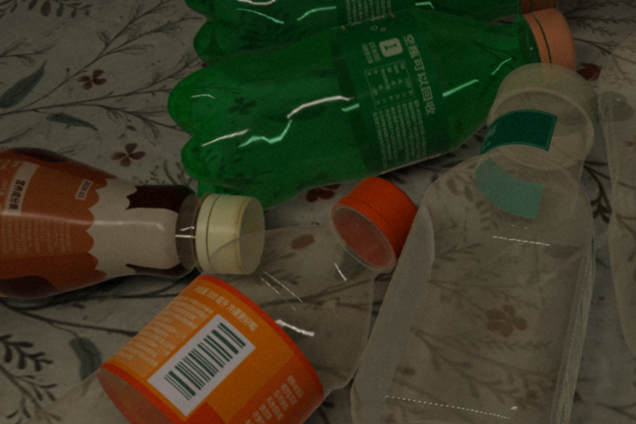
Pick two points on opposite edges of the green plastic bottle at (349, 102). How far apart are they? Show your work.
Actual size ≈ 14.5 cm
Opposite edges: (180, 155), (536, 44)
Size in the image = √((536 − 180)² + (155 − 44)²) = 373 px
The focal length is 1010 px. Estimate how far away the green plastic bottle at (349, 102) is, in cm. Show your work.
Distance = focal length × actual size ÷ size in the image = 1010 × 14.5 ÷ 373 = 39.3 cm
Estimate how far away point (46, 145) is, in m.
0.46
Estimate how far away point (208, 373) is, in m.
0.29
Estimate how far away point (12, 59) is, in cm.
50.9
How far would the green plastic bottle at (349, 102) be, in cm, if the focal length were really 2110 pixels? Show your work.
Distance = focal length × actual size ÷ size in the image = 2110 × 14.5 ÷ 373 = 82.0 cm
